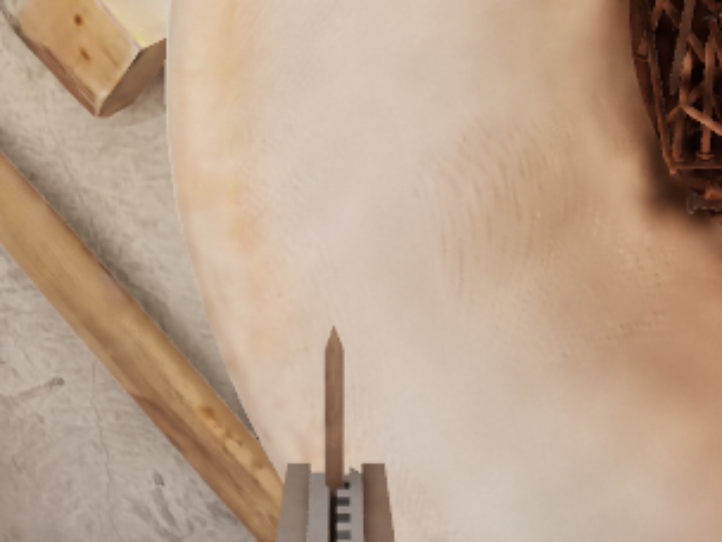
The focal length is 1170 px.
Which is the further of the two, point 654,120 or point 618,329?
point 654,120

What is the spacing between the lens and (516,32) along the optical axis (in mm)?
312

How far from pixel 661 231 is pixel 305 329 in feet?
0.50

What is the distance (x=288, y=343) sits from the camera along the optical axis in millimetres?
248

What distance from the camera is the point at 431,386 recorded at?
27.4 centimetres

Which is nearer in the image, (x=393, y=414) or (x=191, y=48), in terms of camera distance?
(x=191, y=48)

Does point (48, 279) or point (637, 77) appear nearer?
point (637, 77)

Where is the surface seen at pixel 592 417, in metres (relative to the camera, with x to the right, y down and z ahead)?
(0.059, 0.037, 0.303)

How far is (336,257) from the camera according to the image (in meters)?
0.26

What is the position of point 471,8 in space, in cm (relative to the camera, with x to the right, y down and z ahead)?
(2.8, -6.5, 29.0)

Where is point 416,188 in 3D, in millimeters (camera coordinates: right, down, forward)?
(13, -20, 283)

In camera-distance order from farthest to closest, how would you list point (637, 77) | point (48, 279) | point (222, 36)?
1. point (48, 279)
2. point (637, 77)
3. point (222, 36)

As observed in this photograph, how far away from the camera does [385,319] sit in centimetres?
26.9

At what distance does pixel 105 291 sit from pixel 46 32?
0.427ft

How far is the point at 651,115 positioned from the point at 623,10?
0.111 ft

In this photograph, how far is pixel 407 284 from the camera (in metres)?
0.28

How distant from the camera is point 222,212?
23.7cm

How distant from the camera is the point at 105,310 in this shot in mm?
533

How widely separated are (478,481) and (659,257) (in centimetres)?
11.5

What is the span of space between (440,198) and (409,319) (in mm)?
34

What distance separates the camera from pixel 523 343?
0.30 m

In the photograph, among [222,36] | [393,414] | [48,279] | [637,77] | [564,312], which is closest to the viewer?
[222,36]

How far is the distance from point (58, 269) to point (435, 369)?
303 millimetres
